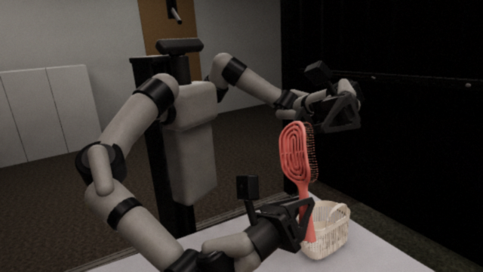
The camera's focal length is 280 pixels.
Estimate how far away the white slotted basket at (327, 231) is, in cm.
77.9
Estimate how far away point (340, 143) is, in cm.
216.2
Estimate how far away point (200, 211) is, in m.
2.263
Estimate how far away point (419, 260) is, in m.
1.639
